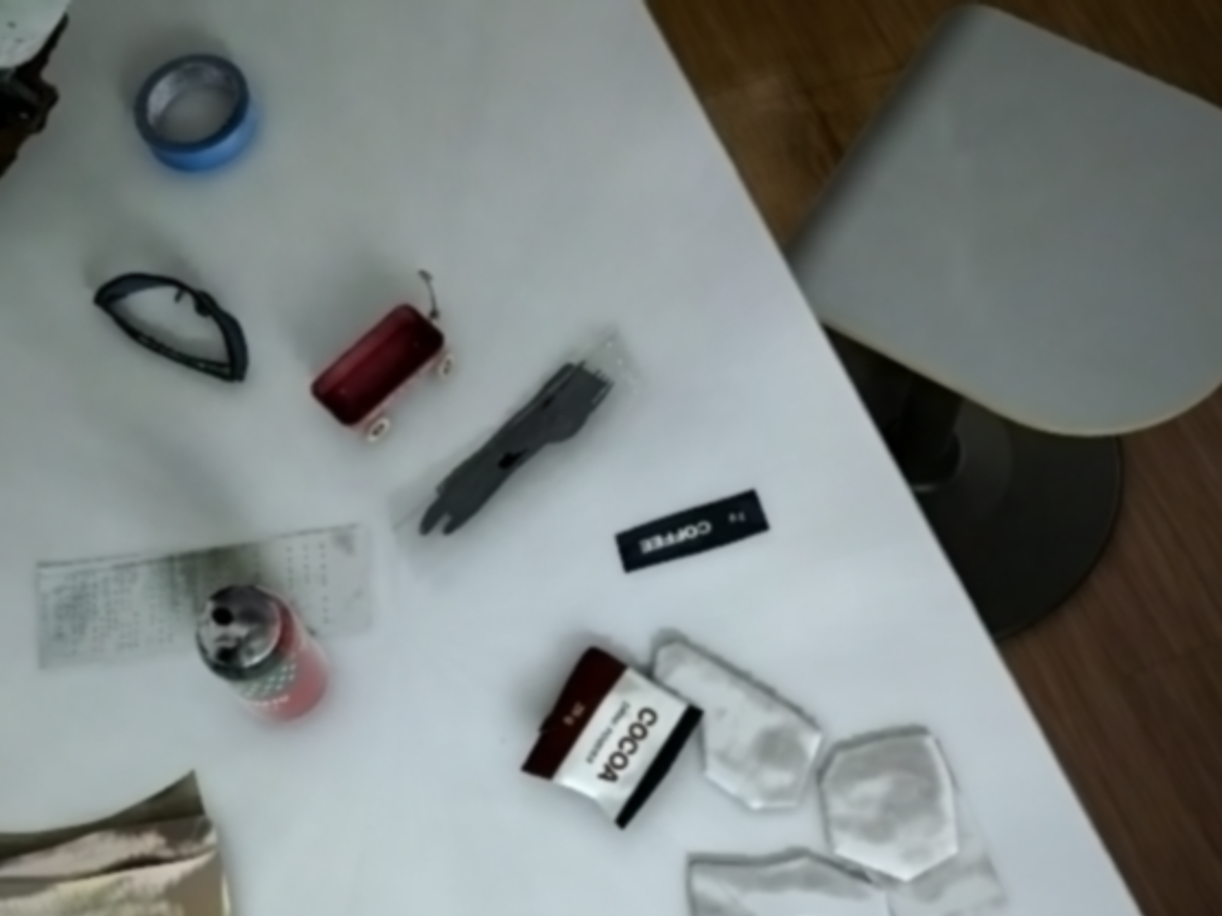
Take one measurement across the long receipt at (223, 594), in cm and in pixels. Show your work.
True size ≈ 24.5 cm
Opposite edges: (39, 618), (368, 577)
Size in the image = √((368 - 39)² + (618 - 577)²) = 332 px
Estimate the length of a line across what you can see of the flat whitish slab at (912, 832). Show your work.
True size ≈ 8.4 cm
Opposite edges: (852, 859), (968, 809)
Size in the image = √((968 - 852)² + (859 - 809)²) = 126 px
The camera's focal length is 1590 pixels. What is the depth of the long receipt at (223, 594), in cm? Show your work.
Distance from the camera = focal length × true size / size in the image = 1590 × 24.5 / 332 = 117.3 cm
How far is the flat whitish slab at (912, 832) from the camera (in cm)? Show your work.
Distance from the camera = focal length × true size / size in the image = 1590 × 8.4 / 126 = 106.0 cm
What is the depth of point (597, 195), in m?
1.238
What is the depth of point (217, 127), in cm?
129.6
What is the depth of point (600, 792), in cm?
105.6
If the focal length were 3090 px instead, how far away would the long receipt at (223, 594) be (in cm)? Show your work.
Distance from the camera = focal length × true size / size in the image = 3090 × 24.5 / 332 = 228.0 cm
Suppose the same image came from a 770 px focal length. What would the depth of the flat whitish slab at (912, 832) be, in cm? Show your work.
Distance from the camera = focal length × true size / size in the image = 770 × 8.4 / 126 = 51.3 cm
